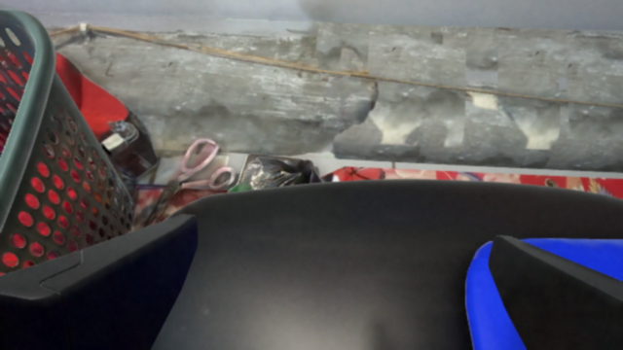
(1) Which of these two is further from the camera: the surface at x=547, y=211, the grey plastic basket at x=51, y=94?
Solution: grey plastic basket at x=51, y=94
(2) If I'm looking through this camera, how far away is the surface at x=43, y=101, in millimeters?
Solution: 321
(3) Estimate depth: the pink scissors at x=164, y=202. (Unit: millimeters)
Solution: 587
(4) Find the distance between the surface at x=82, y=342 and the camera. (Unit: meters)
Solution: 0.063
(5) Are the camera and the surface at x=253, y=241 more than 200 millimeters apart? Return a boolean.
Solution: True
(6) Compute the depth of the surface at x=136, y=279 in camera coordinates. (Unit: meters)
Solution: 0.077
